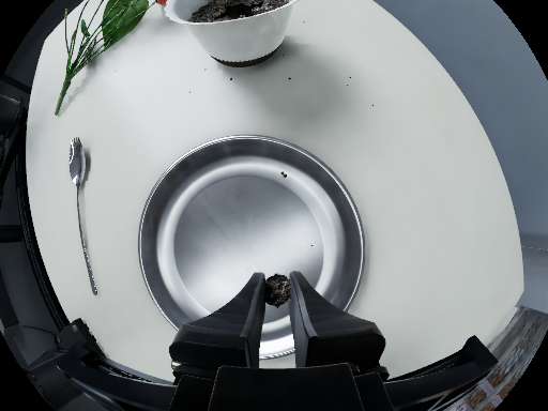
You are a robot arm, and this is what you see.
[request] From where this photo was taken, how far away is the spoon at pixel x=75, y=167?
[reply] 18.1 cm
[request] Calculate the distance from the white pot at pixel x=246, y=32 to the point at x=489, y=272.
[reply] 40.2 cm
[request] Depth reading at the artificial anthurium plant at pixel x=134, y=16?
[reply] 17.9 cm
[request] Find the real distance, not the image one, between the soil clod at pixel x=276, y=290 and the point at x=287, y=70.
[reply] 20.4 cm
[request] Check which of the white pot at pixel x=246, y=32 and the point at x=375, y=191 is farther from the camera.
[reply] The point at x=375, y=191
